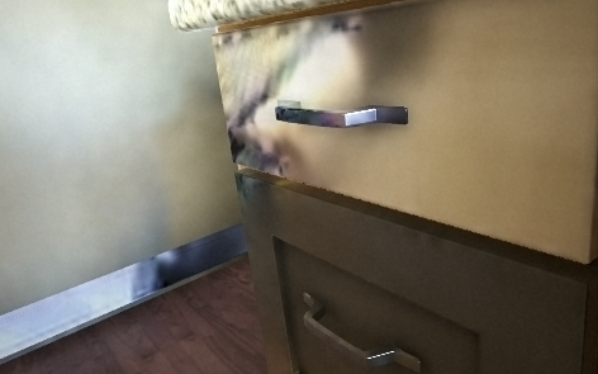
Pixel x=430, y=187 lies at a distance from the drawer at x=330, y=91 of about ten centimetres.
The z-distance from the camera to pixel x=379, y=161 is thirty centimetres.
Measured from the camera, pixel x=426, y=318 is thirty-two centimetres away.
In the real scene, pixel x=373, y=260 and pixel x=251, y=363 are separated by one hundred nine centimetres, point to point.
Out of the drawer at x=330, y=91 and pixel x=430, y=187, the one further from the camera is the drawer at x=330, y=91.
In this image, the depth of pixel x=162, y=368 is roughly one hundred thirty-three centimetres.
